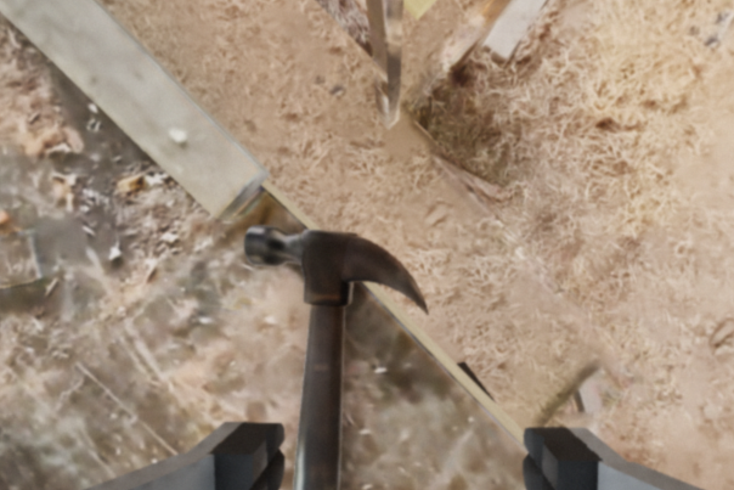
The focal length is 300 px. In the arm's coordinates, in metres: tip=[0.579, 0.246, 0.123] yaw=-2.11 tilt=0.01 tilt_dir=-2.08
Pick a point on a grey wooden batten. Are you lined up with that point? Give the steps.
Grey wooden batten: pixel (77, 22)
Where the gripper would land: (400, 338)
Gap right in the image ≈ -0.223 m
Gap up in the image ≈ 0.220 m
Image right, in the arm's axes = (cos(yaw), sin(yaw)) = (cos(-2.11), sin(-2.11)) = (-0.513, -0.858)
Image up, in the arm's axes = (-sin(yaw), cos(yaw)) = (0.858, -0.513)
Move = gap right × image right + gap up × image up = -0.223 × (-0.513, -0.858) + 0.220 × (0.858, -0.513) = (0.303, 0.078) m
Goal = tip + move = (0.579, 0.246) + (0.303, 0.078) = (0.882, 0.324) m
Length of the move = √(0.303² + 0.078²) = 0.313 m
Lined up (within 0.02 m)? 0.313 ≥ 0.02, so no
